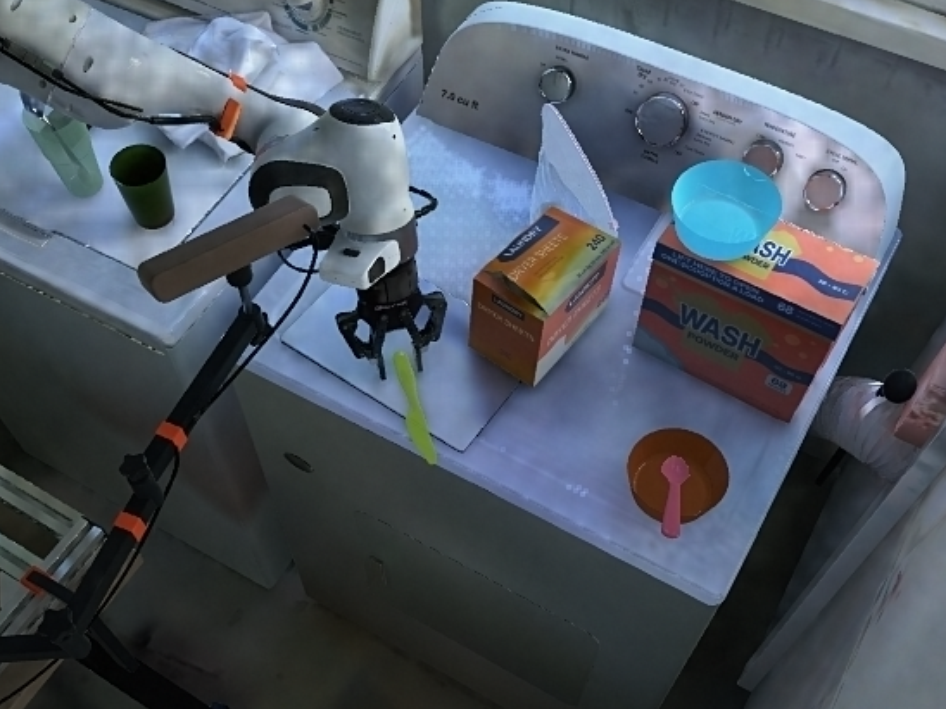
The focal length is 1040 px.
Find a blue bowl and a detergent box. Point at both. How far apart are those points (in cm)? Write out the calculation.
Blue bowl: at (743, 214), depth ≈ 119.2 cm
Detergent box: at (724, 311), depth ≈ 120.9 cm
Difference across the image ≈ 11.0 cm
Depth difference = 120.9 - 119.2 = 1.7 cm
Straight-line distance = √(difference across the image² + depth difference²) = √(11.0² + 1.7²) = 11.1 cm
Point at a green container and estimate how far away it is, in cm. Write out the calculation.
Position in the image: (142, 188)
Opposite edges: (128, 146), (167, 225)
Size in the image = √((167 - 128)² + (225 - 146)²) = 88 px
Physical size ≈ 11.8 cm
Distance = focal length × physical size / size in the image = 1040 × 11.8 / 88 = 139.5 cm
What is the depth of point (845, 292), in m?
1.133
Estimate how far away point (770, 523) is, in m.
2.240
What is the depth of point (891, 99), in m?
1.530
